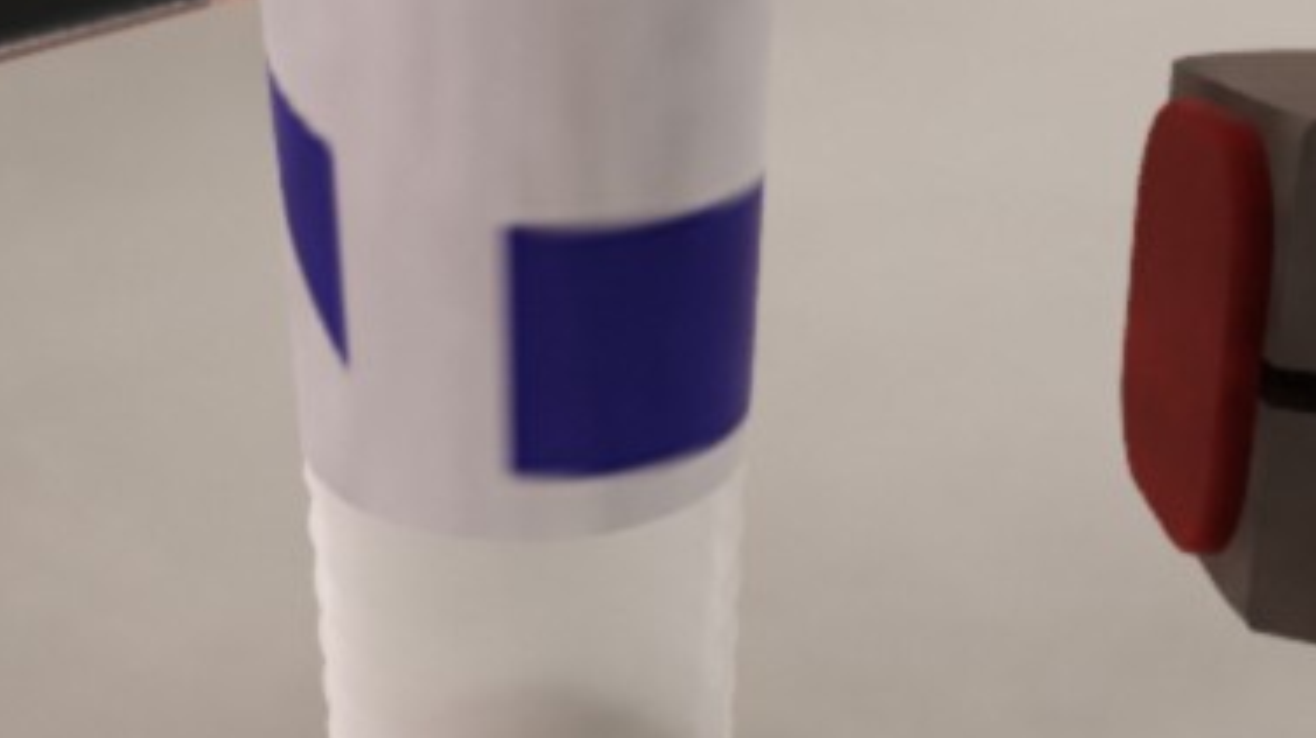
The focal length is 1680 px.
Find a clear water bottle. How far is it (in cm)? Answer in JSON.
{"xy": [561, 190], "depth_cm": 18.2}
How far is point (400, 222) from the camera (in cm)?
18.7
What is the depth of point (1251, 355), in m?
0.11
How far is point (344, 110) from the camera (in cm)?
18.5
